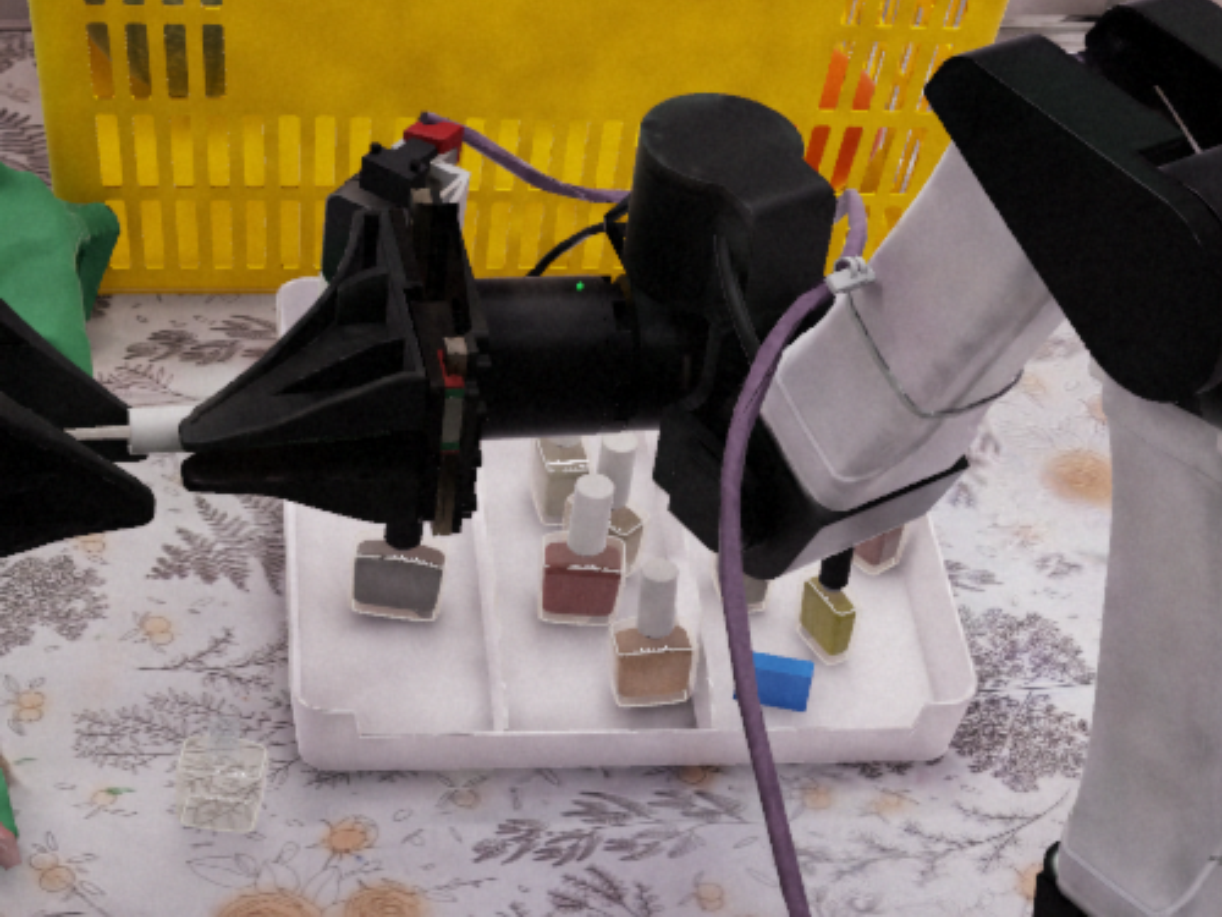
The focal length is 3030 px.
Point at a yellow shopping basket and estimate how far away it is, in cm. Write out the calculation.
Position in the image: (362, 72)
Edge pixels: (29, 18), (1001, 18)
Apparent size = 1001 - 29 = 972 px
True size ~ 41.5 cm
Distance from the camera = focal length * true size / apparent size = 3030 * 41.5 / 972 = 129.4 cm
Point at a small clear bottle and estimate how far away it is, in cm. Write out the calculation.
Position in the image: (216, 778)
Edge pixels: (176, 767), (266, 778)
Apparent size = sqrt((266 - 176)**2 + (778 - 767)**2) = 91 px
True size ~ 3.2 cm
Distance from the camera = focal length * true size / apparent size = 3030 * 3.2 / 91 = 106.5 cm
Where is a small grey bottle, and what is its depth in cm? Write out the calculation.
Position in the image: (392, 592)
Edge pixels: (349, 568), (447, 580)
Apparent size = sqrt((447 - 349)**2 + (580 - 568)**2) = 99 px
True size ~ 3.9 cm
Distance from the camera = focal length * true size / apparent size = 3030 * 3.9 / 99 = 119.4 cm
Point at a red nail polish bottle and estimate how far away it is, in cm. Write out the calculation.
Position in the image: (580, 585)
Edge pixels: (537, 578), (625, 578)
Apparent size = 625 - 537 = 88 px
True size ~ 3.5 cm
Distance from the camera = focal length * true size / apparent size = 3030 * 3.5 / 88 = 120.5 cm
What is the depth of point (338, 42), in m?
1.28
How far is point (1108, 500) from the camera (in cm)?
135.8
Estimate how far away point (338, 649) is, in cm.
119.7
